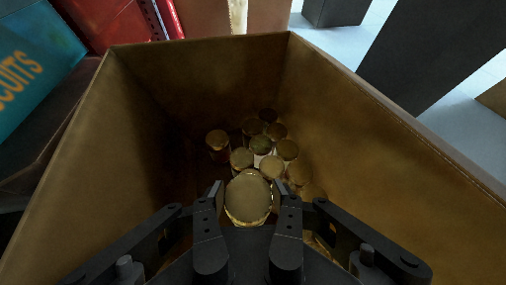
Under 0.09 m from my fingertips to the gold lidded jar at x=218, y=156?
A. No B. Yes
A
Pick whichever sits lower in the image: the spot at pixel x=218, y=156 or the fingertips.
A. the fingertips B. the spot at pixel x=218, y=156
A
